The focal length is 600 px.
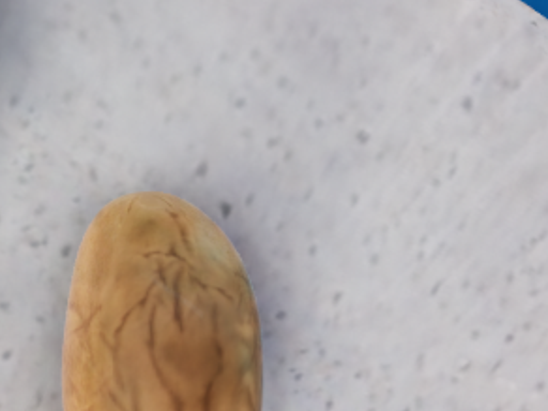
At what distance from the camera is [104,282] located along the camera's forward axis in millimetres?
137

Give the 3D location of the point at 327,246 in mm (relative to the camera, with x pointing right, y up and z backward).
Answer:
(16, -13, -199)

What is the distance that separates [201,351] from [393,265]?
90 mm

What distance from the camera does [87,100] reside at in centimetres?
17.8

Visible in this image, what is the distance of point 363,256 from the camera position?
20.3cm

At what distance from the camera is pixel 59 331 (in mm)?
170

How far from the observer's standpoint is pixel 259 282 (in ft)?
0.628

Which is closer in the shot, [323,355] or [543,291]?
[323,355]

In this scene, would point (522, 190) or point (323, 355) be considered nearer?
point (323, 355)

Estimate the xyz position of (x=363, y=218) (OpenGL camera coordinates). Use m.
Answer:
(0.028, -0.004, -0.204)

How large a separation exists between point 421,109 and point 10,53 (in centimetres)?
13.5

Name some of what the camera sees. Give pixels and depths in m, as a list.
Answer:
- brown potato (167, 361): 0.133 m

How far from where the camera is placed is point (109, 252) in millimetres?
140

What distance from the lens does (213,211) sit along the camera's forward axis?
18.8 centimetres

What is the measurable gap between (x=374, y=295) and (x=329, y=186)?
0.125 ft

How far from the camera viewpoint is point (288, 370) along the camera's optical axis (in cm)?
19.2

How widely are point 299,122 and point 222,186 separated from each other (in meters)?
0.033
